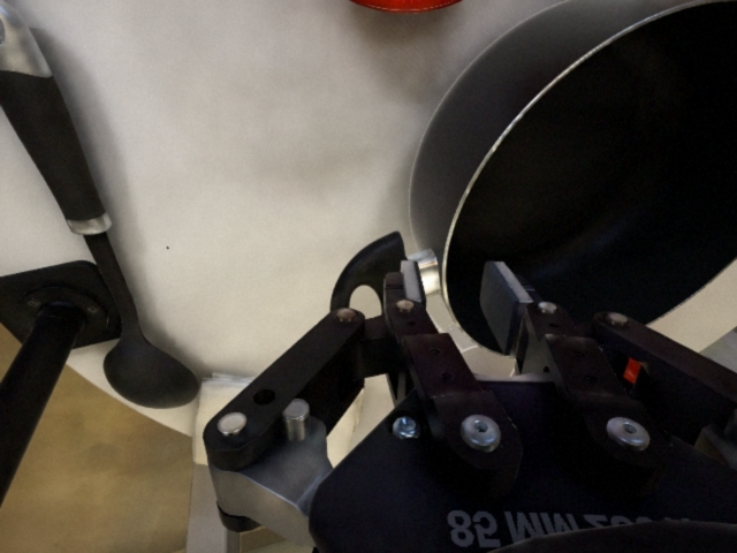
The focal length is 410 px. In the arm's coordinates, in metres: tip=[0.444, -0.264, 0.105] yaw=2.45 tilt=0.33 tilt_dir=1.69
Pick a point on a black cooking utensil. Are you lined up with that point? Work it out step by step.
Black cooking utensil: pixel (82, 203)
Where the gripper would land: (364, 143)
Offset right in the picture: about -0.184 m
Offset up in the picture: about -0.016 m
Picture right, in the arm's axes = (cos(yaw), sin(yaw)) = (cos(2.45), sin(2.45)) = (-0.770, 0.638)
Picture up, in the arm's axes = (-sin(yaw), cos(yaw)) = (-0.638, -0.770)
Move = offset right * picture right + offset up * picture up = -0.184 * (-0.770, 0.638) + (-0.016) * (-0.638, -0.770) = (0.152, -0.105) m
New position = tip + move = (0.444, -0.264) + (0.152, -0.105) = (0.596, -0.369) m
Distance to move = sqrt(0.152^2 + (-0.105)^2) = 0.185 m
Lined up (within 0.02 m)? 0.185 >= 0.02, so no
